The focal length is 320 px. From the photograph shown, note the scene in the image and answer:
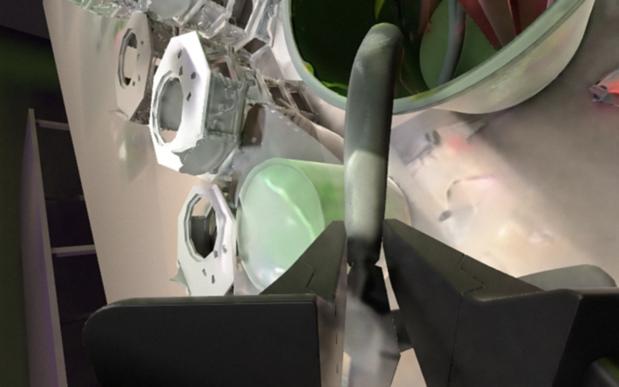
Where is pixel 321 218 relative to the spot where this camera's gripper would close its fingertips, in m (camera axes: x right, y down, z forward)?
(-0.010, 0.002, 0.094)

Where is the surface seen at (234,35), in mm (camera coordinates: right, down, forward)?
(-92, -195, 392)

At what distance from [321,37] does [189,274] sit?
0.858 ft

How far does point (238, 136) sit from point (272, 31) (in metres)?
0.159

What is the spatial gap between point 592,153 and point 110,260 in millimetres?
1046

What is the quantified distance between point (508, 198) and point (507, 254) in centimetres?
4.0

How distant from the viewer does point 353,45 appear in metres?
0.226

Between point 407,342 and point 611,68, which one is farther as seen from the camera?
point 611,68

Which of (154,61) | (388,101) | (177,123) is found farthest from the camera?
(154,61)

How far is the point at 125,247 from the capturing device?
81.8 cm

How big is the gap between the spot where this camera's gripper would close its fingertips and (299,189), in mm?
112

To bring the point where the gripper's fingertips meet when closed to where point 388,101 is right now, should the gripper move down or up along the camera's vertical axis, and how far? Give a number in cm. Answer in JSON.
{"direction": "up", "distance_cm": 5.0}

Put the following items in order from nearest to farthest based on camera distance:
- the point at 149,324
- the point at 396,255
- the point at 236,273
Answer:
the point at 149,324 → the point at 396,255 → the point at 236,273

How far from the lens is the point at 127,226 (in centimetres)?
80.8

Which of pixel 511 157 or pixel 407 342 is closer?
pixel 407 342

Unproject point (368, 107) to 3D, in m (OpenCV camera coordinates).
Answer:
(0.023, -0.033, 0.123)

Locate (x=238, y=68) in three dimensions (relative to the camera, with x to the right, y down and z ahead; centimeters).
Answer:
(-6.1, -10.7, 27.4)

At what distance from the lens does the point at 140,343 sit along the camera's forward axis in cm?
3.8

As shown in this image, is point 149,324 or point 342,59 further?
point 342,59

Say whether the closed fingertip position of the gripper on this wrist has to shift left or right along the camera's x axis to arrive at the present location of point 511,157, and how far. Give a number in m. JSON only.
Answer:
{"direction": "right", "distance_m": 0.128}

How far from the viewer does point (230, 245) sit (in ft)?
0.924

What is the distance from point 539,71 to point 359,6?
0.126 metres

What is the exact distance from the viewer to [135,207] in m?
0.770

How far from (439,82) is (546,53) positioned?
10.0 cm

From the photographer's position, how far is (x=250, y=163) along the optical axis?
0.969ft

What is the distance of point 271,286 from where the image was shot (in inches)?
2.49

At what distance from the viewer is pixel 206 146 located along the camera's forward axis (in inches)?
10.11
